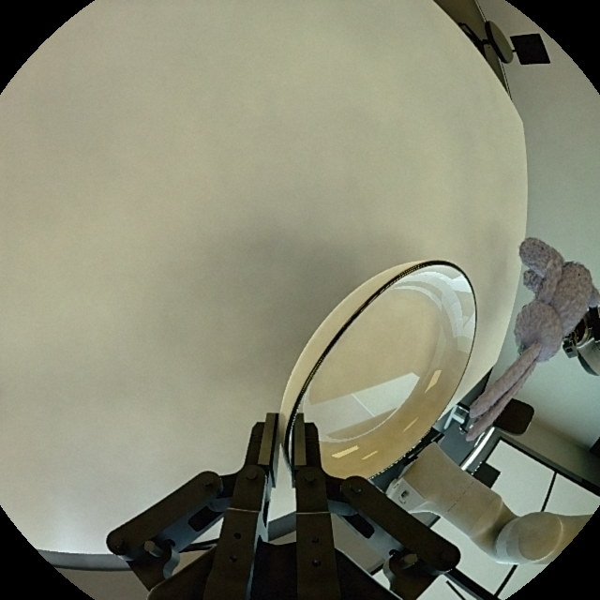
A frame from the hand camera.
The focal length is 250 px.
The camera depth at the white plate located at (x=382, y=379) is 0.174 m.
Depth-wise, the purple rabbit doll located at (x=545, y=315) exceeds point (x=352, y=63) by 0.105 m.
Between point (x=226, y=400) and point (x=424, y=453), the one more in the foreground is point (x=226, y=400).
Measured in 3D, the distance from the purple rabbit doll located at (x=545, y=315) to the white plate located at (x=382, y=379) is 0.307 m.
Of the pair point (x=305, y=310) and point (x=300, y=382), the one farther out is point (x=305, y=310).
Point (x=371, y=379) sits 0.168 m from the camera.
